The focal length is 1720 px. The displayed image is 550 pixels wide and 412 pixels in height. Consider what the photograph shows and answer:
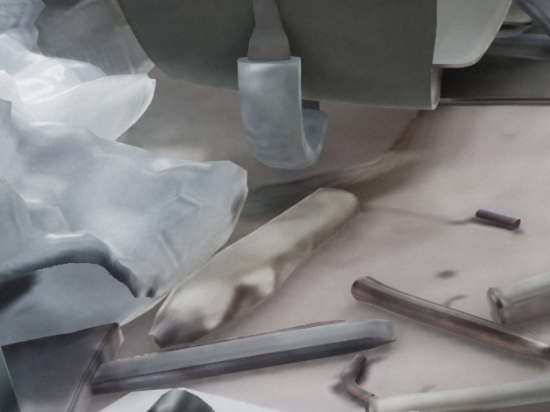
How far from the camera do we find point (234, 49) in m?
0.711

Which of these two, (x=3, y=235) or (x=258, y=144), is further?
(x=258, y=144)

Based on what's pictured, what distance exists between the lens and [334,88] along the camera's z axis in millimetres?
734

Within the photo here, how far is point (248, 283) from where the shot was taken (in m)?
0.655

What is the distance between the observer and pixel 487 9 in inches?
29.76

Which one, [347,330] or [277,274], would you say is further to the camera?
[277,274]

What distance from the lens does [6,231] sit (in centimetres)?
61.5

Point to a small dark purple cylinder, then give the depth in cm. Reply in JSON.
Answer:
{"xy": [485, 216], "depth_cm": 69.8}

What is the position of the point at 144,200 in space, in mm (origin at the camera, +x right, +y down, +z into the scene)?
(-51, -2, 667)

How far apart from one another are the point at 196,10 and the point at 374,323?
0.150 meters

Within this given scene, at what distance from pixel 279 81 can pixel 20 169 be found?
0.359 ft

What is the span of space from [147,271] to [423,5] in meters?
0.148

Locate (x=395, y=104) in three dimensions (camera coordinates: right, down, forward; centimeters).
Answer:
(5.2, -4.4, 74.7)

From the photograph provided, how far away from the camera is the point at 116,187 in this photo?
0.671 metres

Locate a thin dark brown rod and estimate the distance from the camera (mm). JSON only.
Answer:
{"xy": [543, 351], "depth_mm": 591}

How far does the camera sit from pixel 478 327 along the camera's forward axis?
0.609 metres

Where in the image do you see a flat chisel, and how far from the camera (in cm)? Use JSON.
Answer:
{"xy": [240, 350], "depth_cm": 62.4}

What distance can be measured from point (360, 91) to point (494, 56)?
132mm

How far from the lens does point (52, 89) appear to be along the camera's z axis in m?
0.784

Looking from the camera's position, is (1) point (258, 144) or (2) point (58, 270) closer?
(2) point (58, 270)
